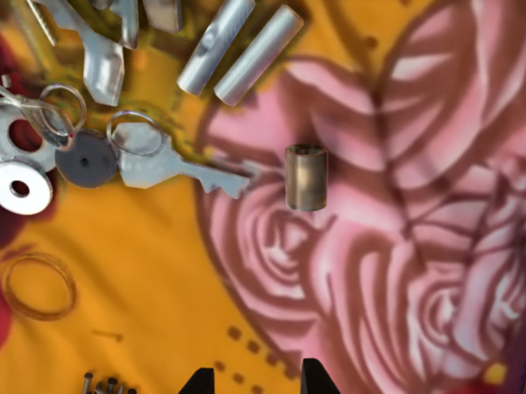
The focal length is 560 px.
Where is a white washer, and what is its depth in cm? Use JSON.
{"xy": [39, 198], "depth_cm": 20.0}
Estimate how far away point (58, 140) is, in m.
0.19
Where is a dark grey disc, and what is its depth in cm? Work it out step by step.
Pixel: (87, 156)
Edges: (74, 144), (107, 182)
Span in the image = sqrt((107 - 74)^2 + (182 - 144)^2) = 50 px
Physical span ≈ 1.7 cm
Depth = focal length * physical span / span in the image = 560 * 1.7 / 50 = 19.0 cm
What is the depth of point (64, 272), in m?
0.21
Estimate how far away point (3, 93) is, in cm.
18.4
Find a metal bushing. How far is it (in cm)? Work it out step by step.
Pixel: (298, 176)
Edges: (306, 143), (306, 212)
Span in the image = 212 - 143 = 69 px
Physical span ≈ 2.5 cm
Depth = focal length * physical span / span in the image = 560 * 2.5 / 69 = 20.3 cm
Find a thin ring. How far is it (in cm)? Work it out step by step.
Pixel: (29, 257)
Edges: (2, 289), (71, 289)
Span in the image = 71 - 2 = 69 px
Physical span ≈ 2.7 cm
Depth = focal length * physical span / span in the image = 560 * 2.7 / 69 = 21.9 cm
